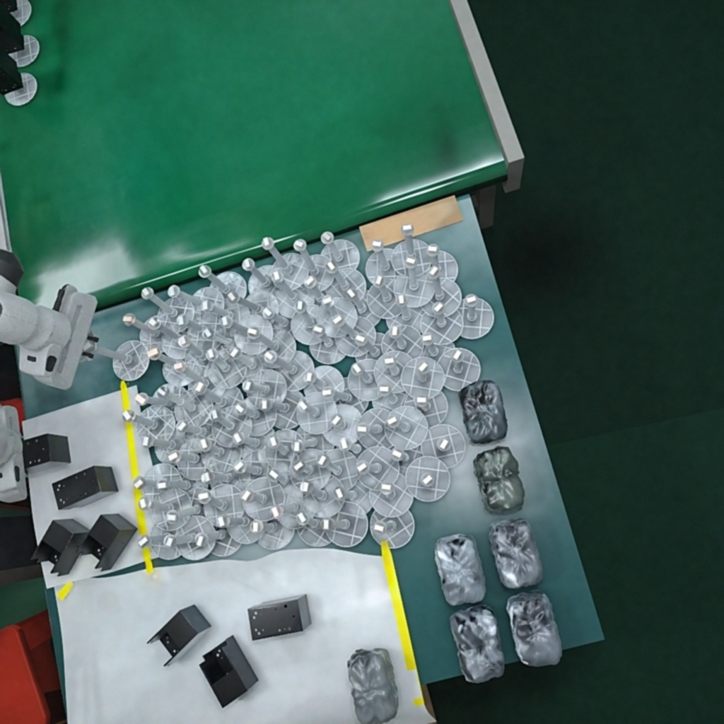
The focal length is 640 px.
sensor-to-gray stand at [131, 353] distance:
1.5 m
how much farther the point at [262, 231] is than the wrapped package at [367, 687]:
0.3 m
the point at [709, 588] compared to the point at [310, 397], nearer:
The point at [310, 397]
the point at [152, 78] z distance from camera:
1.7 m
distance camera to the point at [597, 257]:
2.1 m
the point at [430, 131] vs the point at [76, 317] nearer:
The point at [76, 317]
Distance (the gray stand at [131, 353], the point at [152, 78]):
0.7 m
